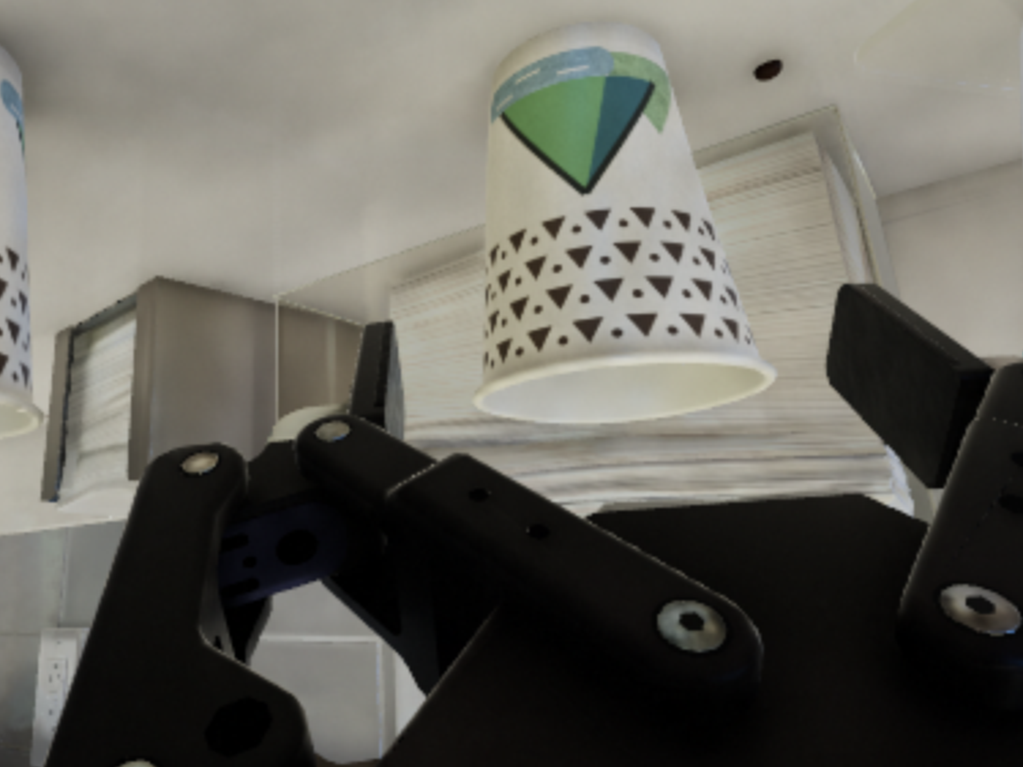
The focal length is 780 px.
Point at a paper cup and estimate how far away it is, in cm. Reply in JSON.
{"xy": [568, 197], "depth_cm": 22.1}
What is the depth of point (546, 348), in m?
0.209
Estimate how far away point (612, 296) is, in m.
0.206
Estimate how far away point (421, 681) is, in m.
0.104
